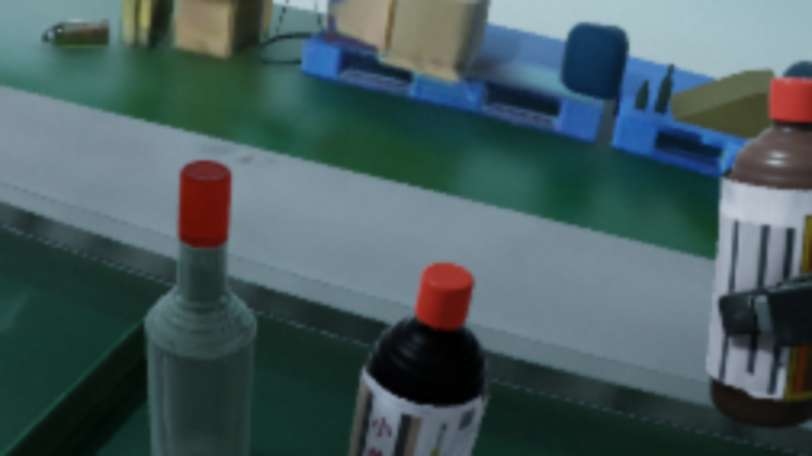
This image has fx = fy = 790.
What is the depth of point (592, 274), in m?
0.830
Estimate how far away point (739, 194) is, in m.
0.363
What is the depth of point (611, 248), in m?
0.893
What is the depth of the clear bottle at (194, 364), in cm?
47.9
